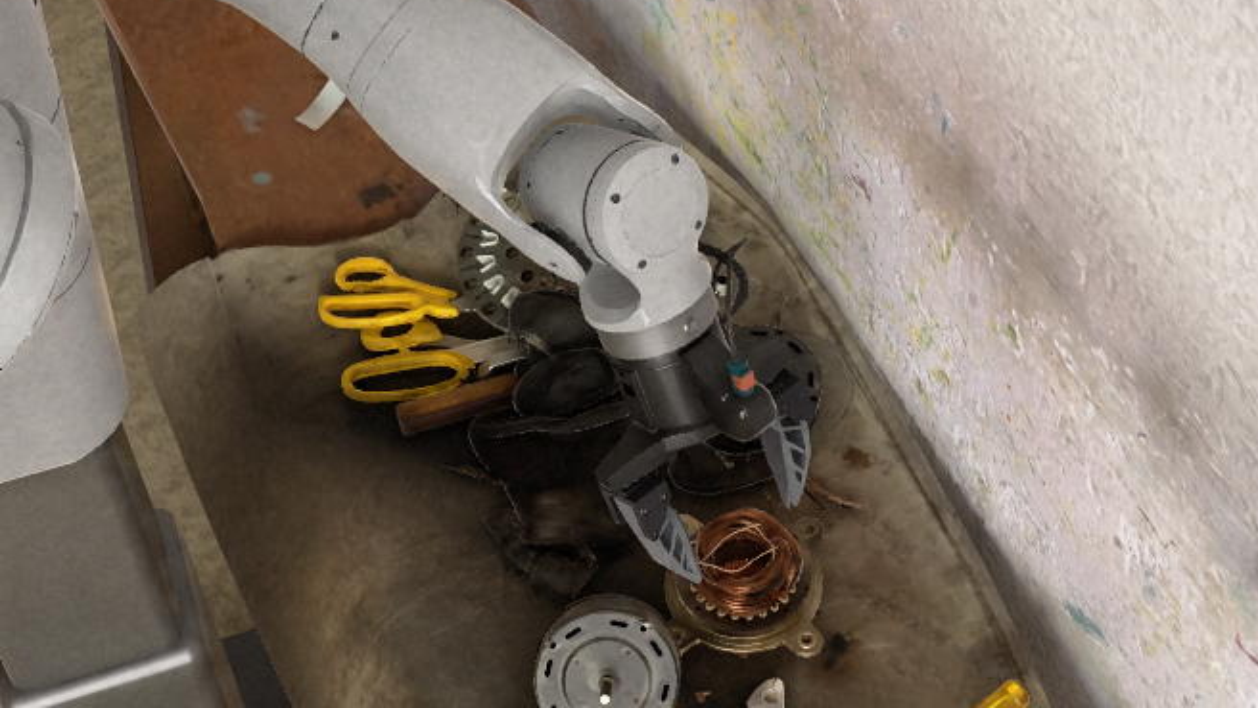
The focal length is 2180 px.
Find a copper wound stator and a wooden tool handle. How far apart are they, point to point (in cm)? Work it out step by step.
Copper wound stator: at (781, 580), depth ≈ 140.4 cm
Wooden tool handle: at (440, 405), depth ≈ 155.9 cm
Difference across the image ≈ 26.2 cm
Depth difference = 155.9 - 140.4 = 15.5 cm
Straight-line distance = sqrt(difference across the image^2 + depth difference^2) = sqrt(26.2^2 + 15.5^2) = 30.4 cm
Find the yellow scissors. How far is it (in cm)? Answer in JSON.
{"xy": [422, 334], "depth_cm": 161.0}
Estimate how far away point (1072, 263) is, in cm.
125.6
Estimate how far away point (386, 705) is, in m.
1.459
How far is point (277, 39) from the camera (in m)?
1.847
